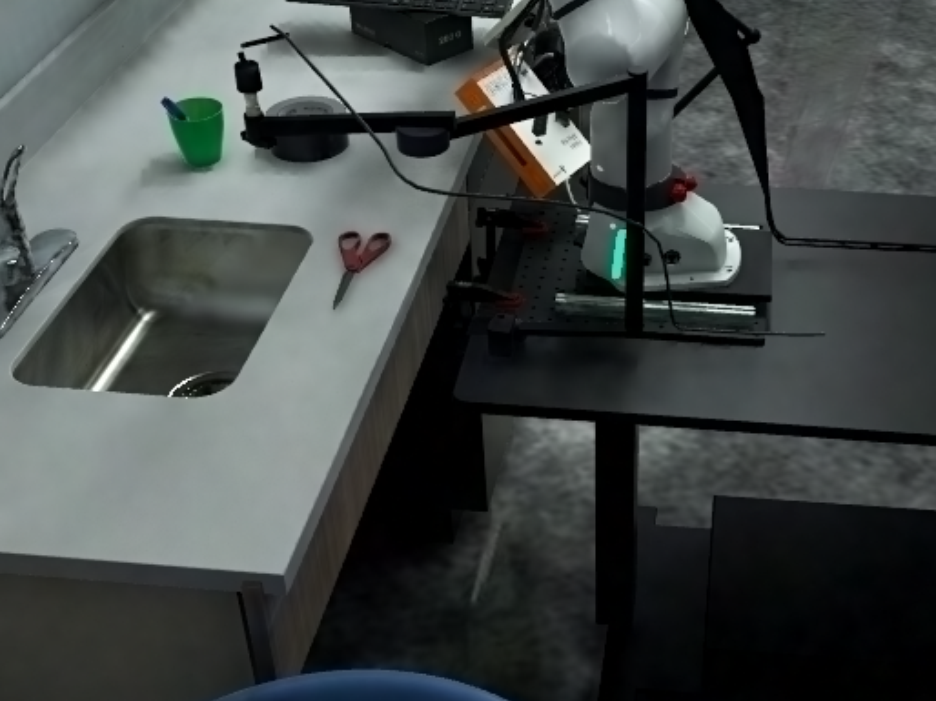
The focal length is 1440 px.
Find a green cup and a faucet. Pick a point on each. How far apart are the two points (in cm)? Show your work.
Green cup: at (199, 152), depth: about 203.0 cm
Faucet: at (57, 243), depth: about 185.1 cm
Difference across the image: about 19.1 cm
Depth difference = 203.0 - 185.1 = 17.9 cm
Total distance = sqrt(difference across the image^2 + depth difference^2) = sqrt(19.1^2 + 17.9^2) = 26.2 cm
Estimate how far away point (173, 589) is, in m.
1.43
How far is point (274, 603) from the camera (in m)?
1.43
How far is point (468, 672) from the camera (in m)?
2.41
